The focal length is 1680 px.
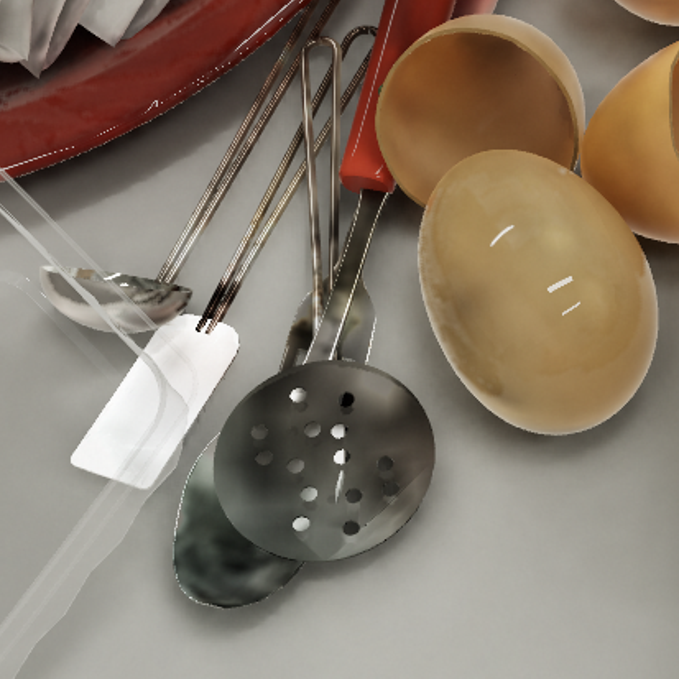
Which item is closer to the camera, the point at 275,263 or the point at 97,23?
the point at 275,263

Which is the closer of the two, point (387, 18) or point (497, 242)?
point (497, 242)

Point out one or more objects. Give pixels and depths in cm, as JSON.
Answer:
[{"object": "brown egg", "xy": [566, 280], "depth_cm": 31.6}, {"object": "skimmer", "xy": [268, 525], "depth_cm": 34.4}]

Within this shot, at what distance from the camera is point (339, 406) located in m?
0.357

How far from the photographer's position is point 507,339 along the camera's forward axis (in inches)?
12.54

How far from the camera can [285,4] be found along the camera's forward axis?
0.397 m

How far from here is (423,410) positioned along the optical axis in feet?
1.155

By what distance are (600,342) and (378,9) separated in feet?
0.463

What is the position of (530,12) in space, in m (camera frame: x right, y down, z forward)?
(0.047, -0.080, 0.411)

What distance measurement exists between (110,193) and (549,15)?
0.116 metres

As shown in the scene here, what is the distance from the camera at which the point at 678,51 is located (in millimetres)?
335

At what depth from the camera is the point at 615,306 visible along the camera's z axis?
1.044ft

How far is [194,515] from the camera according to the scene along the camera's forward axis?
0.348 metres

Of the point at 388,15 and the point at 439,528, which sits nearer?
the point at 439,528

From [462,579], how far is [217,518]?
0.052 m

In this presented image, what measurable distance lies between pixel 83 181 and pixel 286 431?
10.0cm

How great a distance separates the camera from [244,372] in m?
0.376

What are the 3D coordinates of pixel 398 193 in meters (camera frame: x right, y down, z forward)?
(0.014, -0.034, 0.392)
